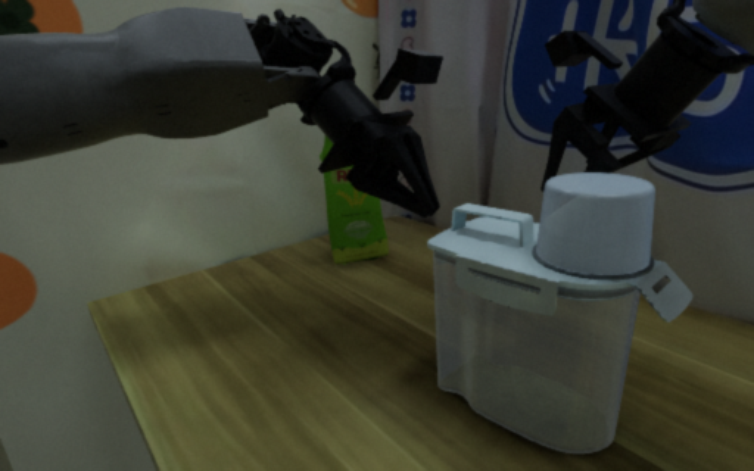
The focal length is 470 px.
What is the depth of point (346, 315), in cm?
61.1
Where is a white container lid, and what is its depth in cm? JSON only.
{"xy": [488, 252], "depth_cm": 37.9}
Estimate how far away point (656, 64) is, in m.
0.376
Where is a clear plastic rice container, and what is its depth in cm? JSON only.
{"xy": [582, 364], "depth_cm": 34.5}
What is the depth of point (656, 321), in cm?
56.2
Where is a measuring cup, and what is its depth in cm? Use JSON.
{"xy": [582, 224], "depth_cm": 31.8}
